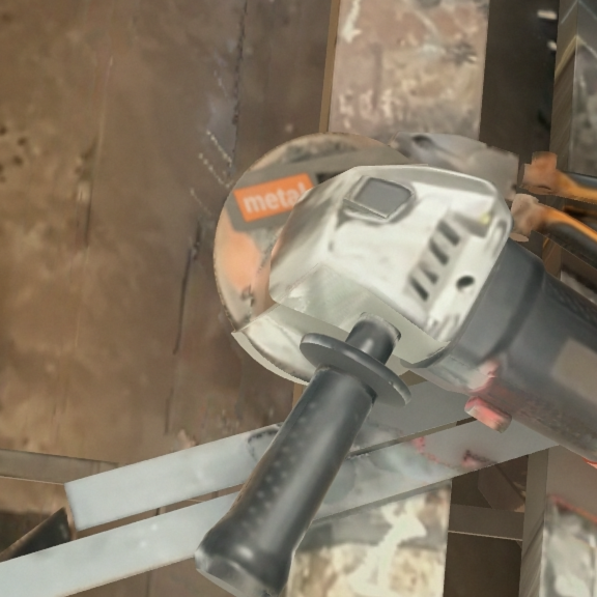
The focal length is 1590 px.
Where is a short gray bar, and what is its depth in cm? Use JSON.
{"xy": [89, 510], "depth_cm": 72.6}
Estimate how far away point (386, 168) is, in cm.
68.0
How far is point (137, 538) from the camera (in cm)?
72.6
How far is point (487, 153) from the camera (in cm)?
76.5
